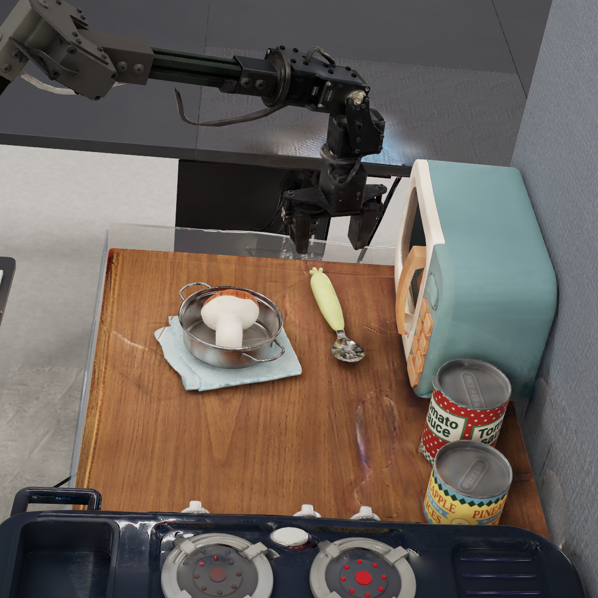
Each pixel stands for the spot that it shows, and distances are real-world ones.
The distance from pixel column 485, row 70 to pixel column 112, row 53 is 77.0 cm.
A string stretched from pixel column 472, row 199 to the spoon @ column 332, row 314 would measure 18.2 cm.
The spoon @ column 332, row 314 is at a depth of 119.0 cm.
